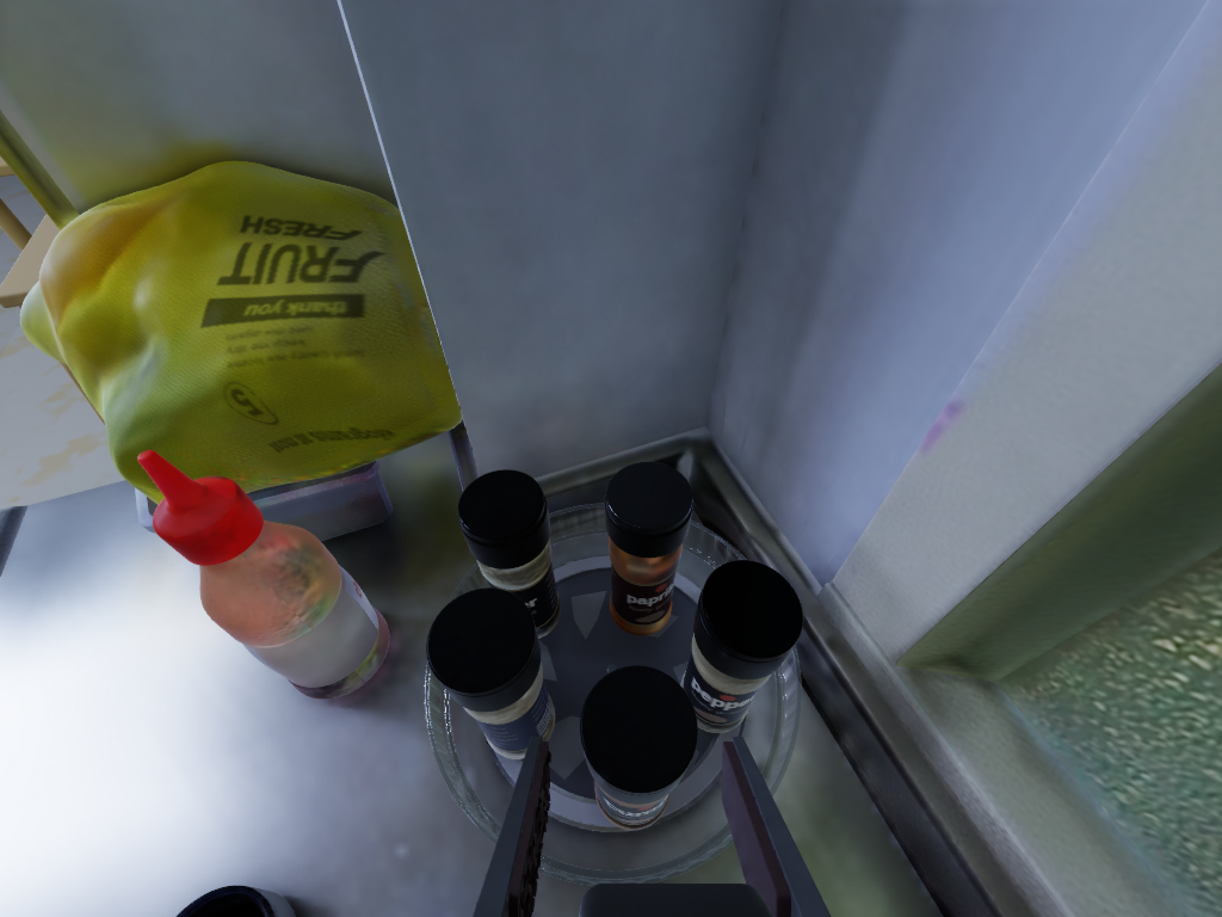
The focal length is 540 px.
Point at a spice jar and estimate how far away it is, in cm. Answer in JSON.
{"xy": [486, 498], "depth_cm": 24.7}
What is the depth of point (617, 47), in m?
0.203
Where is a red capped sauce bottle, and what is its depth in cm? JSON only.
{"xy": [271, 583], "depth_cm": 23.6}
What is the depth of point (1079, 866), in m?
0.212
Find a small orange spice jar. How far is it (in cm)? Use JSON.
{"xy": [641, 490], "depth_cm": 24.6}
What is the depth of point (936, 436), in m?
0.200
